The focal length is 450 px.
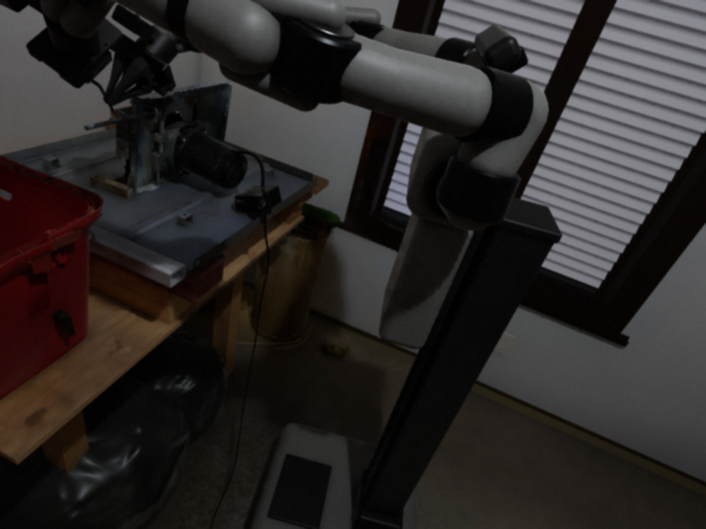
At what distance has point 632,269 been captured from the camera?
163.2 centimetres

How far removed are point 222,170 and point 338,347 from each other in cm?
125.1

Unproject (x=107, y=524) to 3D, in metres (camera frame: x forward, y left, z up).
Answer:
(1.110, 0.604, -0.641)

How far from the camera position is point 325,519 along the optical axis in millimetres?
1293

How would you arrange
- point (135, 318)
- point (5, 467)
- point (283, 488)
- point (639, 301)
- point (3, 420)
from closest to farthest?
point (3, 420) < point (135, 318) < point (5, 467) < point (283, 488) < point (639, 301)

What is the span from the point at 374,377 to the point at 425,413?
3.430 ft

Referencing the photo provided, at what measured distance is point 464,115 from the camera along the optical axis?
502 mm

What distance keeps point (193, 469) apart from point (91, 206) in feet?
3.65

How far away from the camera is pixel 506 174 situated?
569 millimetres

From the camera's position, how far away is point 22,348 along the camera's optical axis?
72.0 cm

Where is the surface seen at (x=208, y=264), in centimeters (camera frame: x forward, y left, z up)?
(88.8, 28.5, 0.1)

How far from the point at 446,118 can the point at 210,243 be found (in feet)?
1.99

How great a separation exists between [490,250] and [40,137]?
4.435 ft

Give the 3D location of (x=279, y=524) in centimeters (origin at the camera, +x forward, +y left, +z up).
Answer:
(125.3, 20.3, -72.3)

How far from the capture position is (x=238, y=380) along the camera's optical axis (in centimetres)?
185.7

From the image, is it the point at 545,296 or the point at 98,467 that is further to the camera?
the point at 545,296

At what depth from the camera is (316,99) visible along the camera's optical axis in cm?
46.1

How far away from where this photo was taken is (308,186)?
4.090 ft

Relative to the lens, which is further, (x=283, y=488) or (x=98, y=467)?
(x=283, y=488)

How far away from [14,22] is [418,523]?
1.91 m

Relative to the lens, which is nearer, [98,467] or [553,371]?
[98,467]

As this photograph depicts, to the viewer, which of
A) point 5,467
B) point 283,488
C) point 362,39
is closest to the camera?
point 362,39

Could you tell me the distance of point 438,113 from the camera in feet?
1.63
